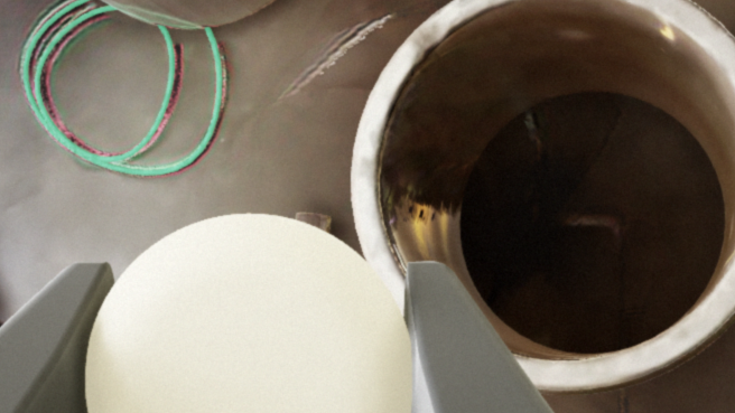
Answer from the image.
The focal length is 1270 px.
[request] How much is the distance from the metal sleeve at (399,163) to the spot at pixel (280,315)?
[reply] about 289 millimeters
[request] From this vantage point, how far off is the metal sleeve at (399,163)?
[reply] about 369 millimeters
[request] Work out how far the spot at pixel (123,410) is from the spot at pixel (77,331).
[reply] about 6 millimeters
